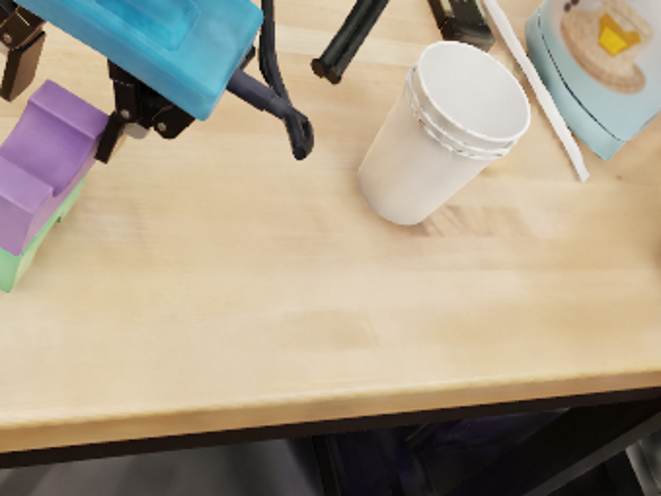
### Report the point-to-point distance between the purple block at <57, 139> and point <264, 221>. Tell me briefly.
That's roughly 0.151 m.

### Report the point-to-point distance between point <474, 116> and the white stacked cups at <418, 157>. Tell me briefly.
That's roughly 0.068 m.

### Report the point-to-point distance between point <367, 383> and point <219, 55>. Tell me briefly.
That's roughly 0.290 m.

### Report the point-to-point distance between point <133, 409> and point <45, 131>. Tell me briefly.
That's roughly 0.145 m.

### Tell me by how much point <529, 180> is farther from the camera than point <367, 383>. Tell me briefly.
Roughly 0.168 m.

